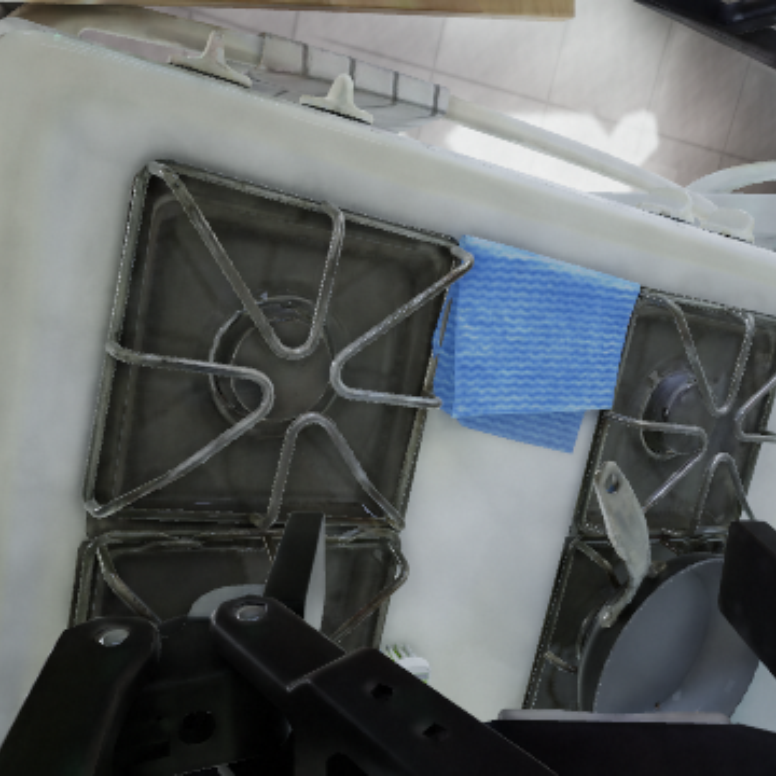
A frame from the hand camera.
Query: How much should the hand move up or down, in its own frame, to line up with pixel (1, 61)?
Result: For the arm to point straight at pixel (1, 61), its up/down shift in the gripper's frame is 14.1 cm up.
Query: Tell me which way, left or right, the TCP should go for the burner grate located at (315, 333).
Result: From what I can see, left.
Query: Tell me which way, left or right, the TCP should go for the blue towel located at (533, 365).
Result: From what I can see, right.
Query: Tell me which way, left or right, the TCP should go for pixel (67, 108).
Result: From what I can see, left.
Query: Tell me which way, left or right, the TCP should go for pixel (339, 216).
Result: From what I can see, left.
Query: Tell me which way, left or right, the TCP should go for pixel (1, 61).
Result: From what I can see, left.
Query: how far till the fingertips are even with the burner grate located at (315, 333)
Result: That'd be 26.8 cm.
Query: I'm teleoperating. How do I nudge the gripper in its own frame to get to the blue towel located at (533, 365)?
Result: Shift 8.6 cm right, 4.5 cm down and 38.2 cm forward.
